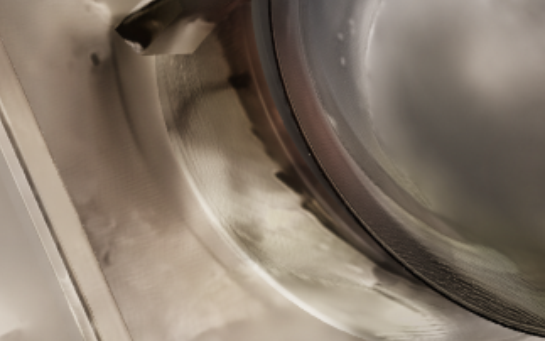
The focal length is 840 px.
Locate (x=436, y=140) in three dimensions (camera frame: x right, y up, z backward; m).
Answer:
(0.139, 0.026, -0.731)

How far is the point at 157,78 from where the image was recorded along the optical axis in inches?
29.92

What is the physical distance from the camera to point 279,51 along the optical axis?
0.589 meters

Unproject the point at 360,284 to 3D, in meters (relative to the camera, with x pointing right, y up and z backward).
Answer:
(0.069, -0.089, -0.685)

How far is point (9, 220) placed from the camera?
680mm

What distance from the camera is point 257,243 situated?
0.720 meters

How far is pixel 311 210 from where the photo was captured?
25.66 inches

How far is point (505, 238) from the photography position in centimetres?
68.6

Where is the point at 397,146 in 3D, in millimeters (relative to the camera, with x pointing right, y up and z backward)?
(102, 21, -697)

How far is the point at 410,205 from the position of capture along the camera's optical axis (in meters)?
0.657

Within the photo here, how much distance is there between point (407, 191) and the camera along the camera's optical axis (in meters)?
0.667

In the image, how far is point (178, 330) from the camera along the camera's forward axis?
70.7 cm
